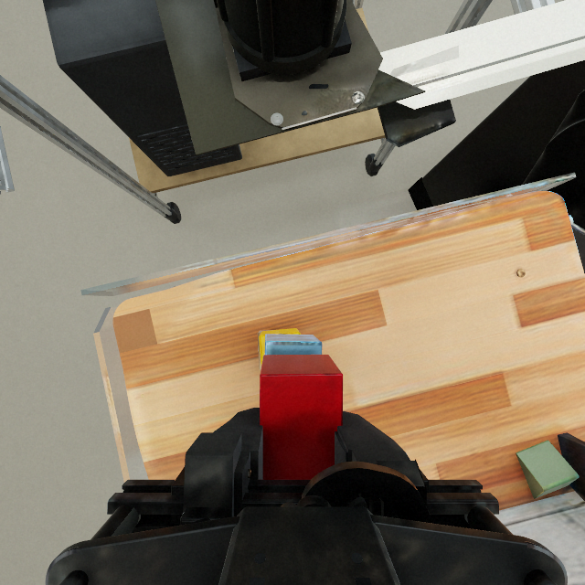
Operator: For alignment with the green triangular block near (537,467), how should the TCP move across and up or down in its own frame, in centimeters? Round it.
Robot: right: 19cm / down: 7cm
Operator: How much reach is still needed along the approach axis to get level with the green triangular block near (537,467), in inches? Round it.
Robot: about 5in
